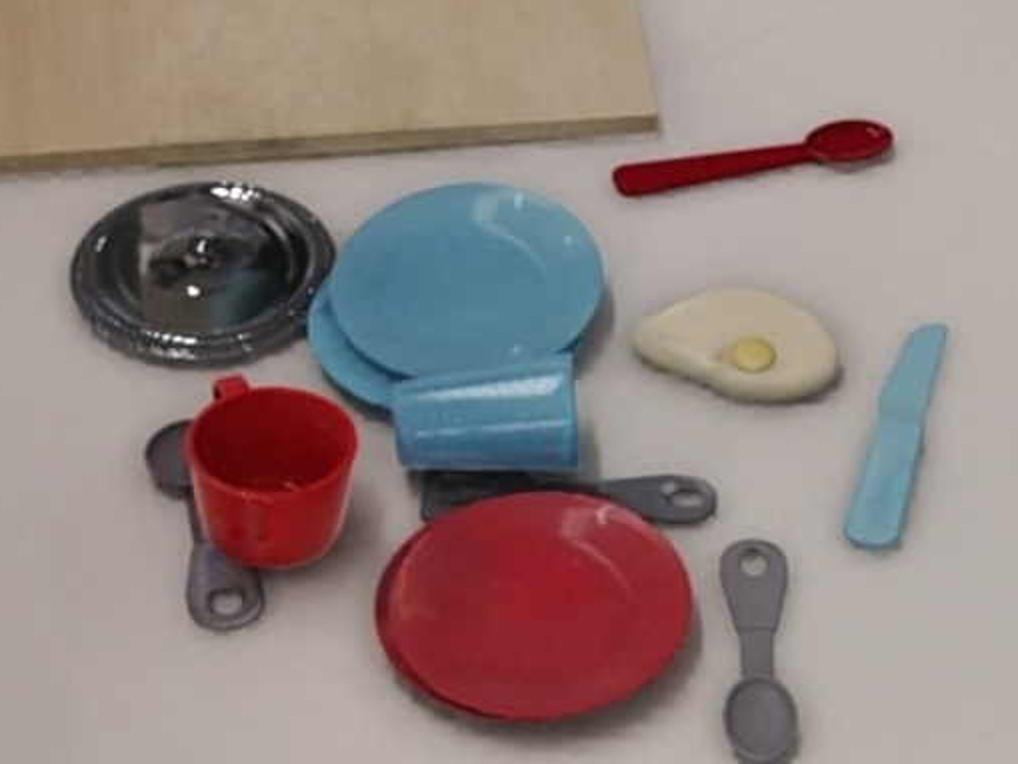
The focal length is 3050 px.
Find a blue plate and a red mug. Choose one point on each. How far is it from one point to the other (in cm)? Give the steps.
Blue plate: at (441, 245), depth ≈ 113.6 cm
Red mug: at (269, 507), depth ≈ 99.5 cm
Gap in the image plane ≈ 9.7 cm
Depth gap = 113.6 - 99.5 = 14.1 cm
Distance = √(gap in the image plane² + depth gap²) = √(9.7² + 14.1²) = 17.1 cm
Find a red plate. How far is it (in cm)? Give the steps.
Location: (555, 625)
Edges: (390, 606), (692, 606)
Size in pixels = 692 - 390 = 302 px
Real size ≈ 9.9 cm
Depth = focal length · real size / size in pixels = 3050 · 9.9 / 302 = 100.0 cm
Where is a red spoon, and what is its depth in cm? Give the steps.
Location: (831, 143)
Edges: (612, 178), (893, 134)
Size in pixels = √((893 - 612)² + (178 - 134)²) = 284 px
Real size ≈ 11.4 cm
Depth = focal length · real size / size in pixels = 3050 · 11.4 / 284 = 122.4 cm
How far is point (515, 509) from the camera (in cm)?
103.7
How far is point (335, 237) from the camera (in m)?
1.150
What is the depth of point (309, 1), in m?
1.236
